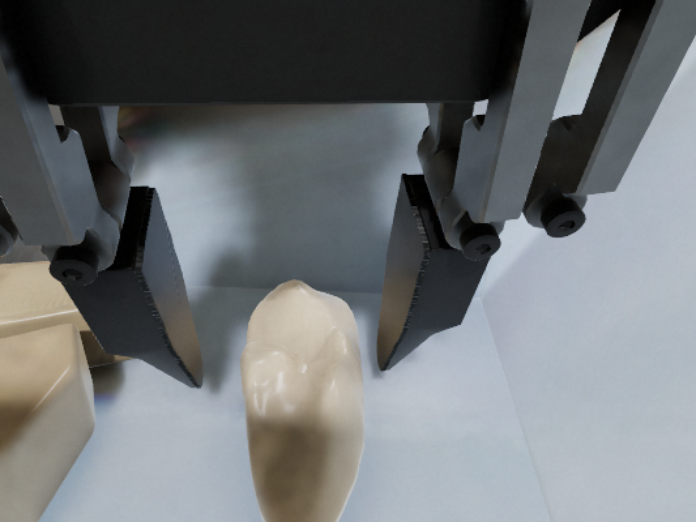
Please report how much more distance separates the camera from the point at x=530, y=486 than from the point at x=615, y=517.
[1] 0.05 meters
[2] 0.09 meters
[3] 0.01 meters
[4] 0.02 meters
Answer:
[4]
What distance separates the point at x=620, y=278 from the camera?
[1] 0.46 meters
[2] 0.86 meters
[3] 0.25 meters
[4] 0.13 meters
Answer:
[4]
Measure how far the point at x=615, y=517 and the point at x=423, y=360 are from each other.
[1] 0.08 meters
[2] 0.04 meters
[3] 0.13 meters
[4] 0.03 meters
Answer:
[1]
From the camera, how far is the point at x=423, y=360?
[1] 0.17 meters
[2] 0.36 meters
Answer:
[1]
What's the distance to the point at x=115, y=163 from the camera position?
[1] 0.14 meters
[2] 0.08 meters
Answer:
[2]
When you look at this picture and think about how far things are from the camera, which would you say is nearer, the point at x=683, y=454 or the point at x=511, y=144?
[1] the point at x=511, y=144
[2] the point at x=683, y=454
Answer:
[1]
What is the true 3D distance from the point at x=115, y=163 to the point at x=620, y=278?
[1] 0.06 meters
[2] 0.12 meters
[3] 0.03 meters
Answer:
[2]
